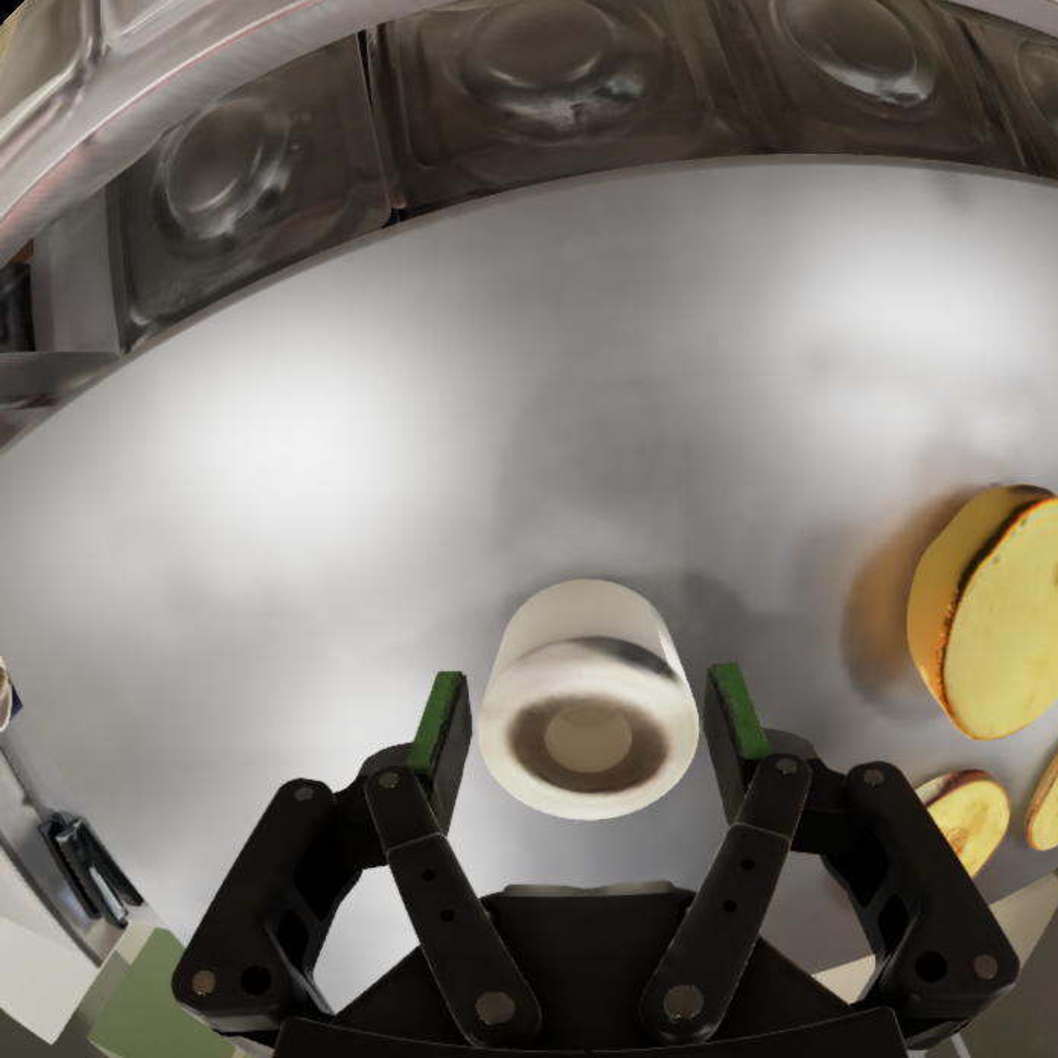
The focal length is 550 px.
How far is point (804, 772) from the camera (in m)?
0.103
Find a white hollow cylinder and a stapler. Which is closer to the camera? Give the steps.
White hollow cylinder: pixel (621, 711), depth ~ 13.4 cm
Stapler: pixel (82, 841), depth ~ 31.2 cm
Depths: 13.4 < 31.2
Answer: white hollow cylinder
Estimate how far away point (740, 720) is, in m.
0.123
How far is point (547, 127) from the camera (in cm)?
18.8
